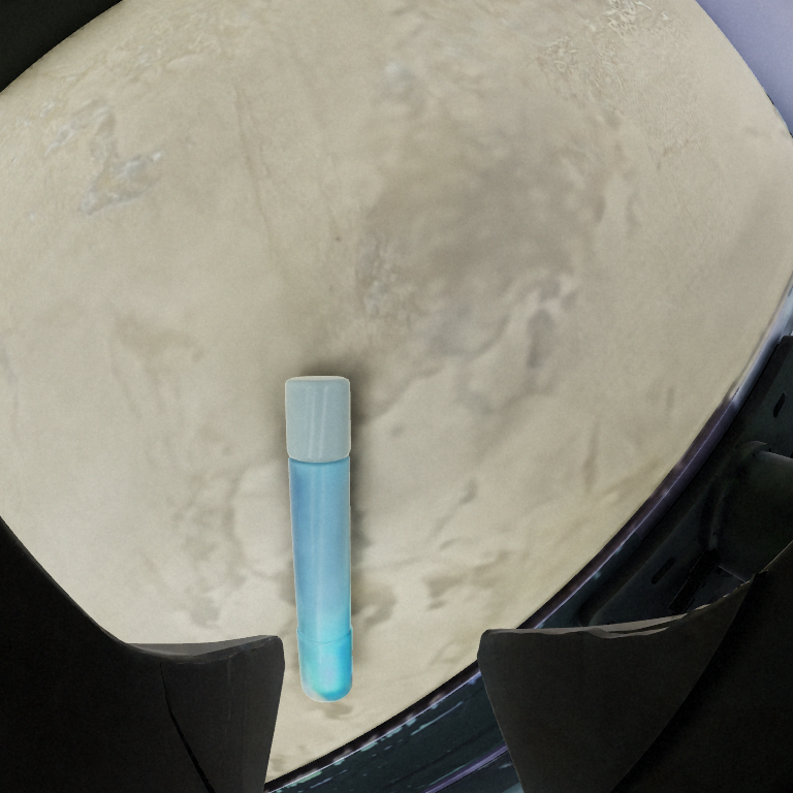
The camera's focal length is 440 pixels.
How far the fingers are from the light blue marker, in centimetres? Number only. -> 4.5
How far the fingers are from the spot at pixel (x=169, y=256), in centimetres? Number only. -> 13.5
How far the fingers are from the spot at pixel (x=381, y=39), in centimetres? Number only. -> 20.2
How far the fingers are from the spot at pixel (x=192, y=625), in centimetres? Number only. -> 10.1
